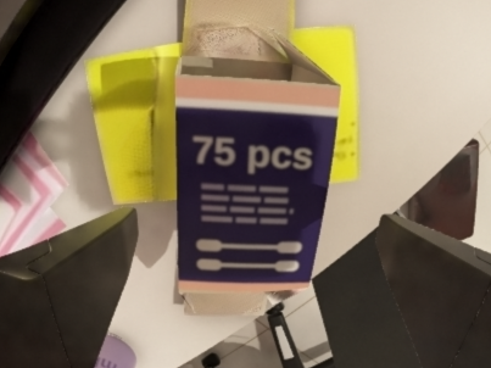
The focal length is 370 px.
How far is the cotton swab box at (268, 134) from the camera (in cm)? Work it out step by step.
Real span ≈ 5.3 cm
Edge pixels: (175, 134), (335, 134)
Span in the image = 335 - 175 = 160 px
Depth = focal length · real span / span in the image = 370 · 5.3 / 160 = 12.3 cm
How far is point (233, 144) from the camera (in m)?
0.12
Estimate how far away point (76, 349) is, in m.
0.07
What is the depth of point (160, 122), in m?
0.17
